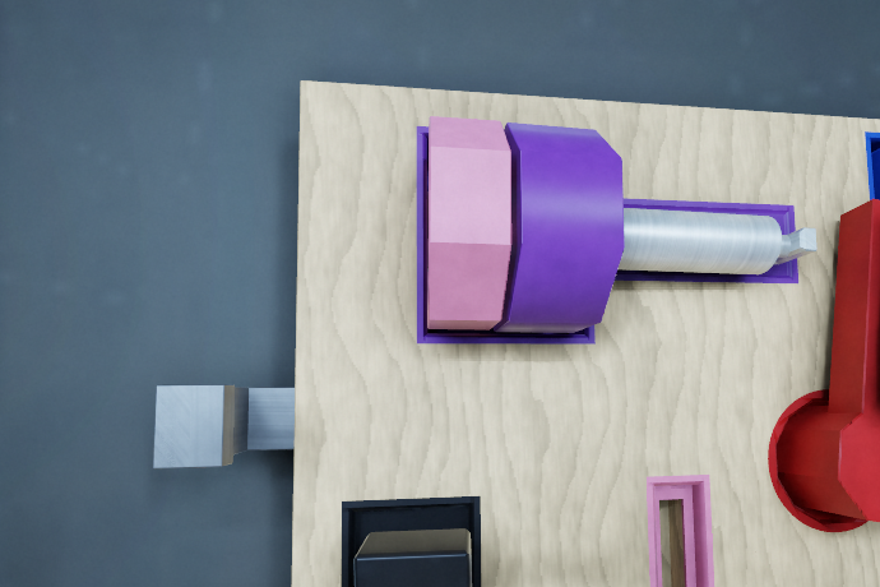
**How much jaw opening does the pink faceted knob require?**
1.5 centimeters

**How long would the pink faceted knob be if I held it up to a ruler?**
4.2 centimeters

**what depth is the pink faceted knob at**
9.0 centimeters

